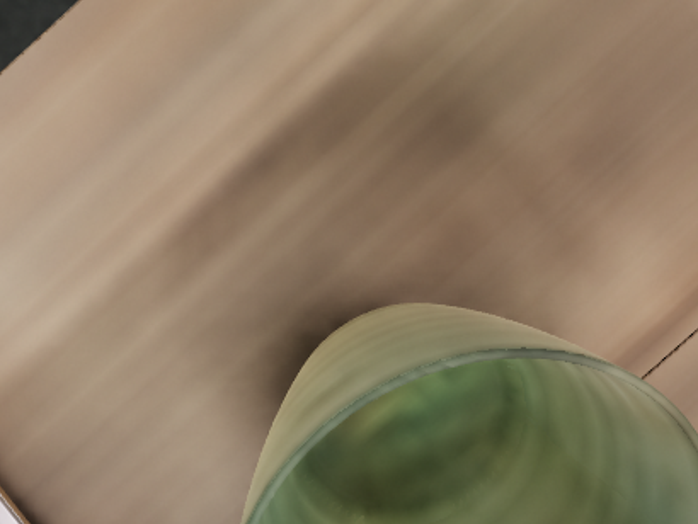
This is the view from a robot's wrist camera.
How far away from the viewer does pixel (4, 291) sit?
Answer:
20.0 centimeters.
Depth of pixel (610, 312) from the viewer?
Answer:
22.6 centimeters.
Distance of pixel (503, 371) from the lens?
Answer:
22.0 centimeters.
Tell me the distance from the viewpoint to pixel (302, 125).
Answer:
19.9 centimeters.
